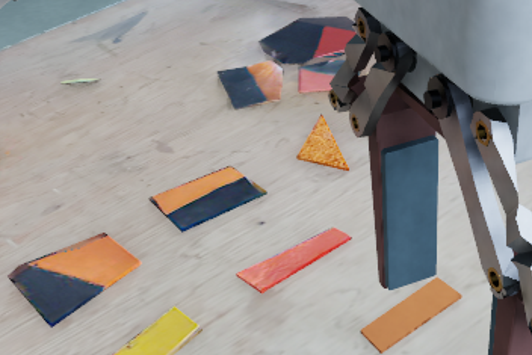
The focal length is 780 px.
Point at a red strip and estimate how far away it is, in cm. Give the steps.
Position in the image: (287, 259)
Endpoints: (247, 283), (348, 235)
Apparent span = √((348 − 247)² + (283 − 235)²) = 112 px
True span ≈ 6.0 cm
Distance from the camera = focal length × true span ÷ apparent span = 780 × 6.0 ÷ 112 = 41.8 cm
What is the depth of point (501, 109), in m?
0.171
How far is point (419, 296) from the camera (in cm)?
37.0
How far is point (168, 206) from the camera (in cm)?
44.5
